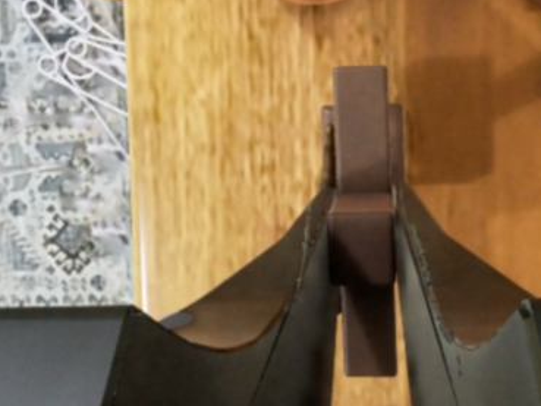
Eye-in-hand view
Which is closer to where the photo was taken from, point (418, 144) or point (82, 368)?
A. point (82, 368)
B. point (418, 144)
A.

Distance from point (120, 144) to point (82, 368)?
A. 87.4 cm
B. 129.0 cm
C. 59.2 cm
B.

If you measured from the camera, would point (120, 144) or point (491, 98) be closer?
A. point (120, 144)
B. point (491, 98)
B.

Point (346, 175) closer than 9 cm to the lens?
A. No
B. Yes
A.

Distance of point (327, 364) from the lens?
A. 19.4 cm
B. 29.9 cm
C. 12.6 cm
C.

